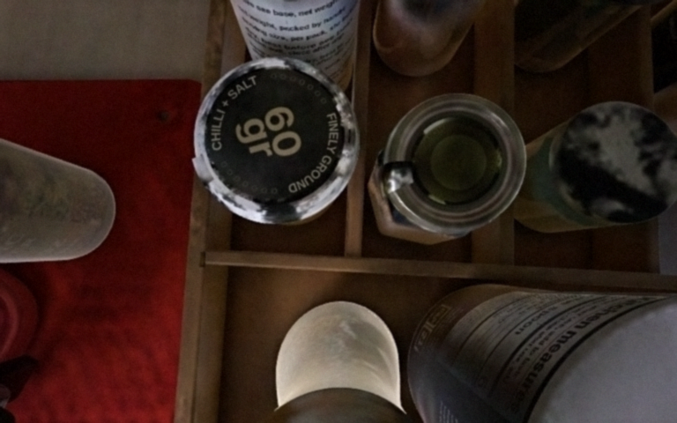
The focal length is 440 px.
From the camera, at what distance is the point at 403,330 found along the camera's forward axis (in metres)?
0.220

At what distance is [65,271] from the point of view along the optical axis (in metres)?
0.228

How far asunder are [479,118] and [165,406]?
0.198 meters

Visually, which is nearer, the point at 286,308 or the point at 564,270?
the point at 564,270

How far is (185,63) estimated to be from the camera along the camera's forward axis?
24.6 cm

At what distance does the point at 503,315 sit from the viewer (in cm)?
13.6

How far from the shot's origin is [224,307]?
218 millimetres

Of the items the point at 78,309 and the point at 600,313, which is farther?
the point at 78,309

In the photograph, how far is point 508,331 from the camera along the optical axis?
0.399ft

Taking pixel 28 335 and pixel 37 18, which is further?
pixel 37 18

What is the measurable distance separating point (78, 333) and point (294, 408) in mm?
195

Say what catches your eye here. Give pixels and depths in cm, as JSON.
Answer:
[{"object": "small jar", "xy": [425, 196], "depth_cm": 15.1}, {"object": "dark canister", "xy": [471, 366], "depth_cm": 12.7}]

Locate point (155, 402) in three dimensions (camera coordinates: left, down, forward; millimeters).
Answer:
(91, 95, 220)

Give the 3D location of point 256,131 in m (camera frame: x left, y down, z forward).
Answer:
(0.027, -0.026, 0.145)

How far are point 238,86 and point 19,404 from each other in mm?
199

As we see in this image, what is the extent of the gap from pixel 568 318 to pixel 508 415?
2.7 centimetres

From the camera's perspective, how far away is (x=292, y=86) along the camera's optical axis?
0.147 meters

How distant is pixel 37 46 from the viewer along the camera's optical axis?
0.809ft
